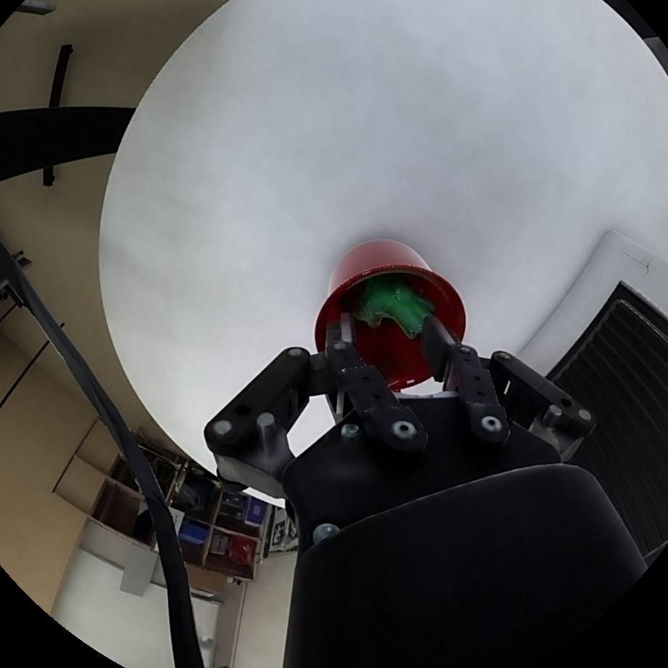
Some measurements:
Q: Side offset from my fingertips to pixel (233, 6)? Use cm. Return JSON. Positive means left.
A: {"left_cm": 10.2}
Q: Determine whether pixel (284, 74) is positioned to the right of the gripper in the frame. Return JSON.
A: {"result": false}
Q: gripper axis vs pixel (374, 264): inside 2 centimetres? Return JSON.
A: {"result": false}
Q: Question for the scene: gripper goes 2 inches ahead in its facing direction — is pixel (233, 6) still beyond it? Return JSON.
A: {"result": false}
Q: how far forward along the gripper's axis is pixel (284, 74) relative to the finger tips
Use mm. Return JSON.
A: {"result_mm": 43}
